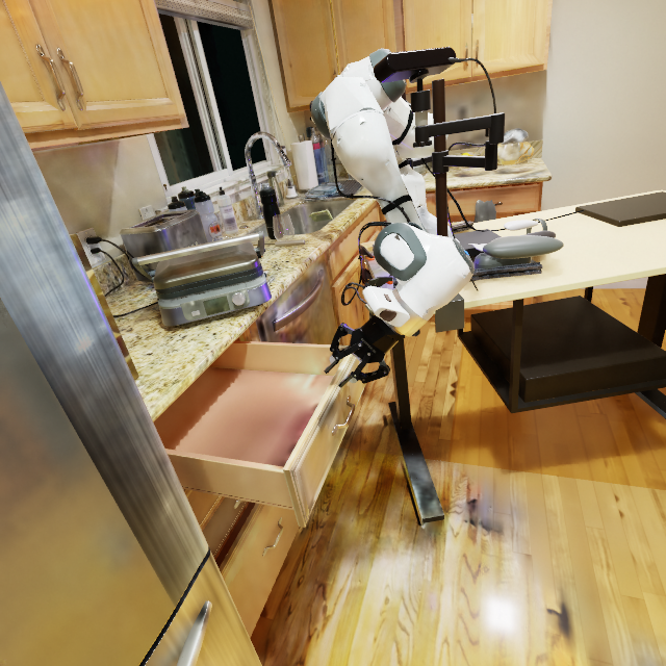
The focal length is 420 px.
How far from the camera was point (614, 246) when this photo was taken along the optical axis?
4.076ft

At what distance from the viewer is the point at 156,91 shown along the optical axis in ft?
4.06

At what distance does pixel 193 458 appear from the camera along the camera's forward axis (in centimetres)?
79.4

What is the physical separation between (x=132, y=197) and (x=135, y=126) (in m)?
0.43

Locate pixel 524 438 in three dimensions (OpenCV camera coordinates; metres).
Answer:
(0.818, 0.450, 1.785)

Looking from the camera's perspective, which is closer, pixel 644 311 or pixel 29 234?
pixel 29 234

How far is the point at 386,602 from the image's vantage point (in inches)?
50.60

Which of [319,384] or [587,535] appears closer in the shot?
[319,384]

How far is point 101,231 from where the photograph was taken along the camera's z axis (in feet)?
4.73

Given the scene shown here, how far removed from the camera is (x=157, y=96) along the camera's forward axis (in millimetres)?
1242

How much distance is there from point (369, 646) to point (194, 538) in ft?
2.58

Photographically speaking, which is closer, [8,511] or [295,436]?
[8,511]

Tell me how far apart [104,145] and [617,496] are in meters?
2.17

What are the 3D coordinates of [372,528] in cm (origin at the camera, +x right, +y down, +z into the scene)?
(14.1, 70.6, 151.6)

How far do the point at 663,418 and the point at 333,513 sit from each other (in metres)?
1.44

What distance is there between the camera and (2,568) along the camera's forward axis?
0.44m

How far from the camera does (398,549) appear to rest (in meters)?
1.43
